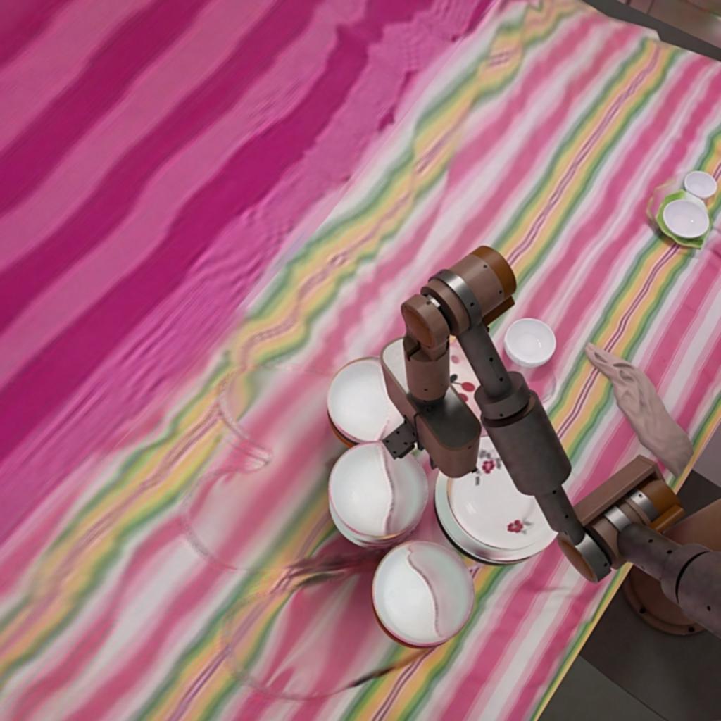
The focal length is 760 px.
Could you estimate how far the crumpled cloth @ x=643, y=392 is from the camera? Answer: It's 1.169 meters away.
Could you estimate how far the small white dish @ x=541, y=344 is from the camera? Answer: It's 1.198 meters away.
Could you estimate how far the white bowl @ x=429, y=584 is from the camera? Answer: It's 0.997 meters away.
Could you estimate how far the point at x=710, y=531 is from the camera? Answer: It's 1.208 meters away.
Could you estimate how far the point at x=383, y=460 is from the camera? Answer: It's 1.052 meters away.
Could you estimate how far the point at x=624, y=521 is from the camera? Answer: It's 0.782 meters away.
Estimate the camera's range to the point at x=686, y=690. Answer: Around 1.461 meters.
Between the point at x=369, y=525 and the point at x=631, y=613, which is nearer the lens? Answer: Going with the point at x=369, y=525.
